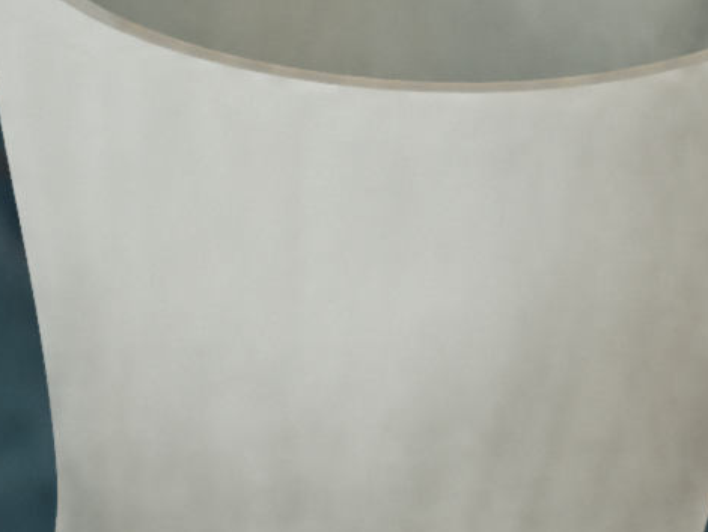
* **camera range to the spot at (520,362) (meters):** 0.12
* **the pitcher at pixel (546,110) distance to camera (meters):** 0.10
* **the spot at (326,281) z-depth (meters):** 0.11
* **farther target (the spot at (442,502), the spot at (457,155)):** spot at (442,502)
